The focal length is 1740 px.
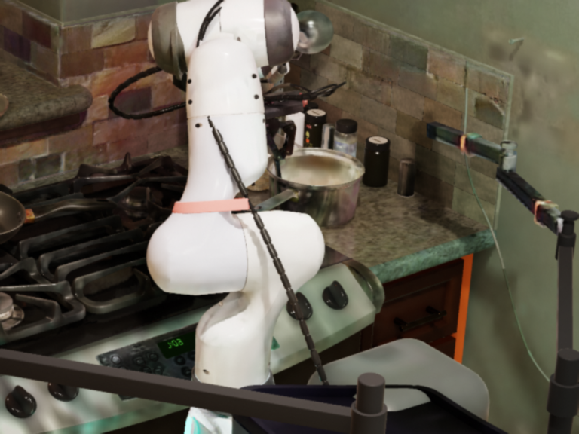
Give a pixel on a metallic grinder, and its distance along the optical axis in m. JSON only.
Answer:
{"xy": [409, 174], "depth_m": 3.250}

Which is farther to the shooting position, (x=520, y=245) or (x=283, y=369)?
(x=520, y=245)

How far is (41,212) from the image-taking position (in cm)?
289.6

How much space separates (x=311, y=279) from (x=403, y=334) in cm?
29.4

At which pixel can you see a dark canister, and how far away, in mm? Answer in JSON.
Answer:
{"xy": [380, 154], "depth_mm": 3275}

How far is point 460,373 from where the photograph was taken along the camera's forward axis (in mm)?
2462

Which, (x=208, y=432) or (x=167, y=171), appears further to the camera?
(x=167, y=171)

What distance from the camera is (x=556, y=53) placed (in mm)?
2956

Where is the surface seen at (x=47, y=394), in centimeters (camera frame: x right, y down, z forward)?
(-35.9, 26.3, 258.0)

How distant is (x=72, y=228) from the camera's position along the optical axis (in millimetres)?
2934

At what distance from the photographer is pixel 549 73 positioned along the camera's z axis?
297.7 cm

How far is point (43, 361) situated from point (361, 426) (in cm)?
39.5

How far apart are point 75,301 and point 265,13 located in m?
0.581

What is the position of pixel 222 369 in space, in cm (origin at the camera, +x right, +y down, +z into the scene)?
(-9.5, 21.8, 248.7)

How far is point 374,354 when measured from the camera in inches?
98.44

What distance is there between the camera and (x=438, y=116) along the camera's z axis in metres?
3.202

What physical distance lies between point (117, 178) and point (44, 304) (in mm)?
507

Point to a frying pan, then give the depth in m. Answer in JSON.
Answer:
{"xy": [9, 227], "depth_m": 2.902}

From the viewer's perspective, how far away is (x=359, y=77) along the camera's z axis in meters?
3.349

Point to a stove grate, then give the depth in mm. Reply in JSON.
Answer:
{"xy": [68, 234], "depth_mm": 2973}
